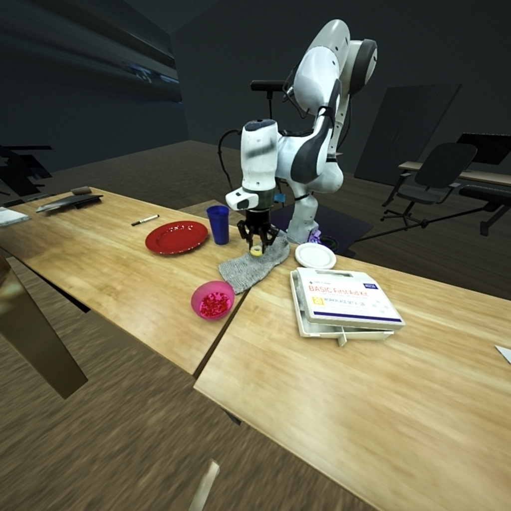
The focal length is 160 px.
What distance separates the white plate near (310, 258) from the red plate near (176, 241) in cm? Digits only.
57.3
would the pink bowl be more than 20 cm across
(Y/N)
N.
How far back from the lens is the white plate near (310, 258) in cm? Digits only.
63.4
